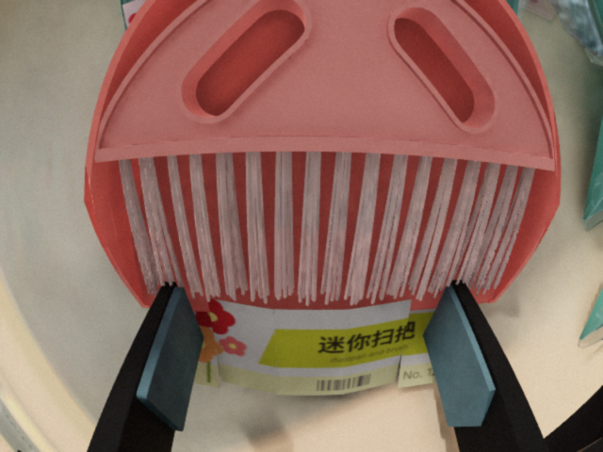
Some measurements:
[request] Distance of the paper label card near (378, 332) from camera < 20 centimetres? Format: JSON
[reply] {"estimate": true}
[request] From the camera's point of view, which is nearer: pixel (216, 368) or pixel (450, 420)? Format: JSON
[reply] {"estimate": "pixel (450, 420)"}
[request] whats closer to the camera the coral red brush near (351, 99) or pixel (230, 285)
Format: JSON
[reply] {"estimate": "coral red brush near (351, 99)"}
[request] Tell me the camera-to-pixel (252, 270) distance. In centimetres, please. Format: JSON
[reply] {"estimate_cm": 8.1}
